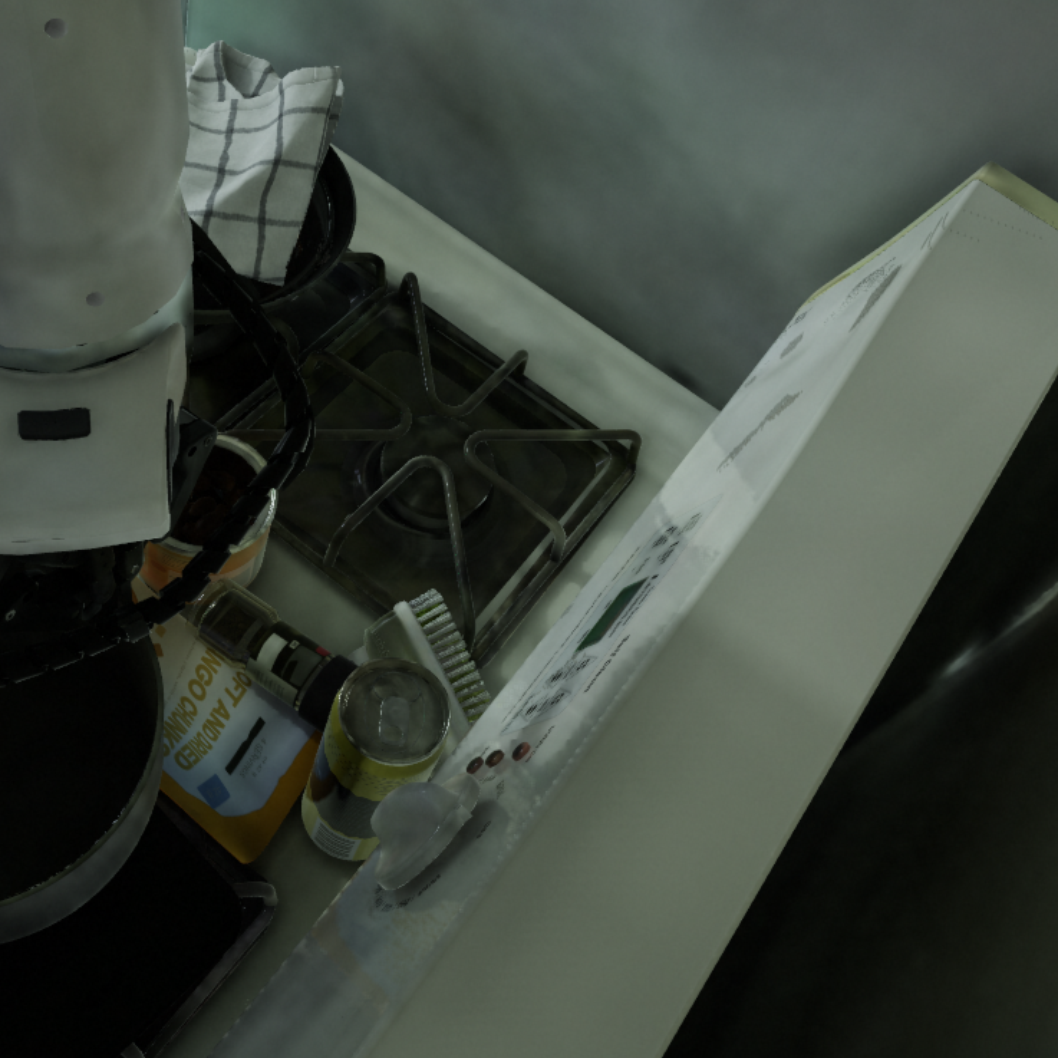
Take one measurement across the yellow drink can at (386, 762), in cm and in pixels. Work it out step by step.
Real size ~ 5.6 cm
Edge pixels: (320, 740), (429, 777)
Apparent size = sqrt((429 - 320)**2 + (777 - 740)**2) = 115 px
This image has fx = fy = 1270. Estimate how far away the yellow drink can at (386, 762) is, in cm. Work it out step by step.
Distance = focal length * real size / apparent size = 1270 * 5.6 / 115 = 61.8 cm
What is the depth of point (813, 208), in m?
0.790
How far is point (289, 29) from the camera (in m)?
0.971
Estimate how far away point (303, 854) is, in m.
0.697
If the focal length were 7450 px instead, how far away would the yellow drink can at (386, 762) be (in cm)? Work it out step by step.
Distance = focal length * real size / apparent size = 7450 * 5.6 / 115 = 362.8 cm
